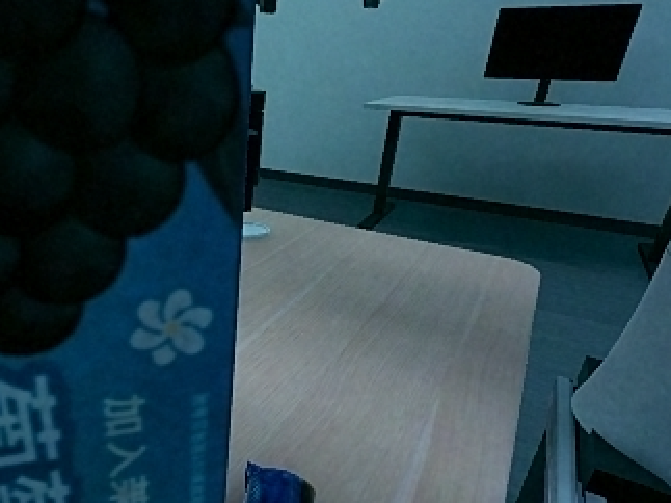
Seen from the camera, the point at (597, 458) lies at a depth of 410 mm.
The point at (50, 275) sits 53 mm from the camera.
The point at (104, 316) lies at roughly 58 mm from the camera.
